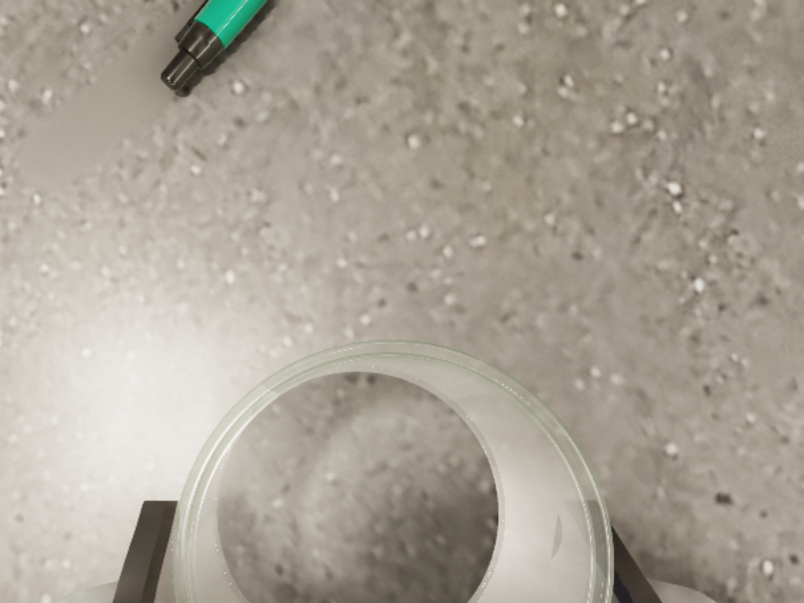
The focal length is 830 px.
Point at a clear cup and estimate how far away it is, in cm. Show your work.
Position in the image: (456, 590)
Opposite edges: (171, 550), (612, 538)
Span in the image = √((612 − 171)² + (550 − 538)²) = 441 px
Actual span ≈ 7.4 cm
Depth = focal length × actual span / span in the image = 830 × 7.4 / 441 = 13.9 cm
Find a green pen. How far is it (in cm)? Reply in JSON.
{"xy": [193, 56], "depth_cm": 22.7}
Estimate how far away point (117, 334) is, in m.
0.233
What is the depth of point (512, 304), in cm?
23.2
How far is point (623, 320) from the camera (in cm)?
23.2
